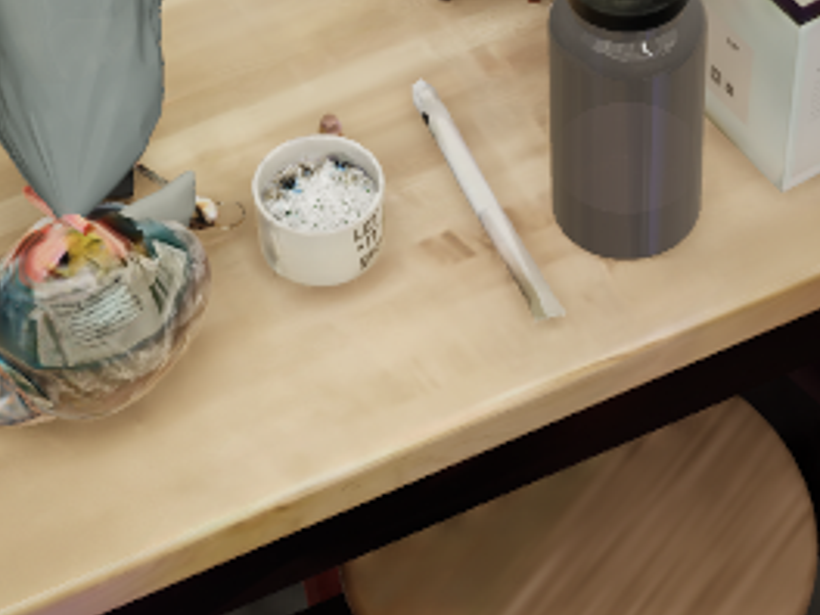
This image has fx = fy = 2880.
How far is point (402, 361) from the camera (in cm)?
171.6
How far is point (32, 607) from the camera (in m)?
1.62
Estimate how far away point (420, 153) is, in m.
1.82
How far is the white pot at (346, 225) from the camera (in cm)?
180.5
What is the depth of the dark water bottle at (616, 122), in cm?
167.2
